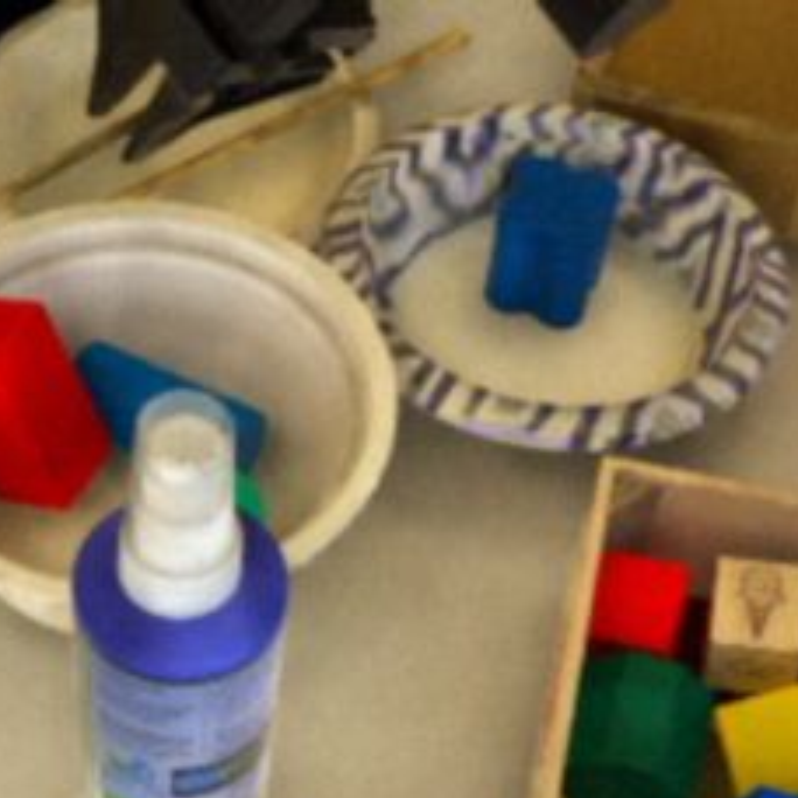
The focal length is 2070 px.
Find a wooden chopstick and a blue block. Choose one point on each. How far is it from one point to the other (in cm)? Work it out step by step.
Wooden chopstick: pixel (99, 138), depth ≈ 71.6 cm
Blue block: pixel (565, 246), depth ≈ 66.7 cm
Gap across the image ≈ 16.1 cm
Depth gap = 71.6 − 66.7 = 4.9 cm
Distance = √(gap across the image² + depth gap²) = √(16.1² + 4.9²) = 16.8 cm
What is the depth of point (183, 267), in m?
0.65
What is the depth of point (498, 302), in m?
0.70
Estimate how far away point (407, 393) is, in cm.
63.8
